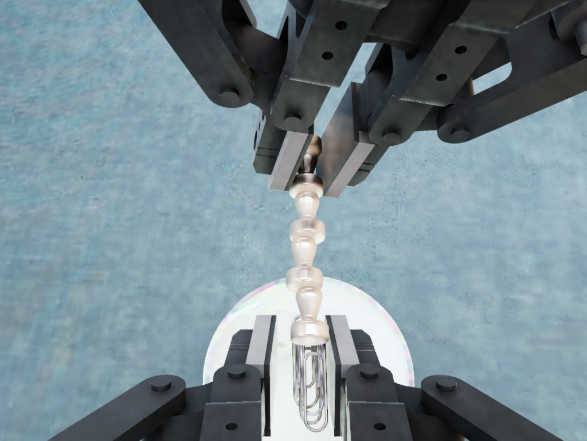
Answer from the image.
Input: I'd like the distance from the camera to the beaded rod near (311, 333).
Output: 15.9 cm
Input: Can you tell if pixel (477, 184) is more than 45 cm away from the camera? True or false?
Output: False
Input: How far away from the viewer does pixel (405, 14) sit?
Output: 11.8 cm
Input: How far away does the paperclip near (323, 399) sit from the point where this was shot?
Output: 16.2 cm
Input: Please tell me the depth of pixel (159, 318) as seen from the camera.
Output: 30.4 cm
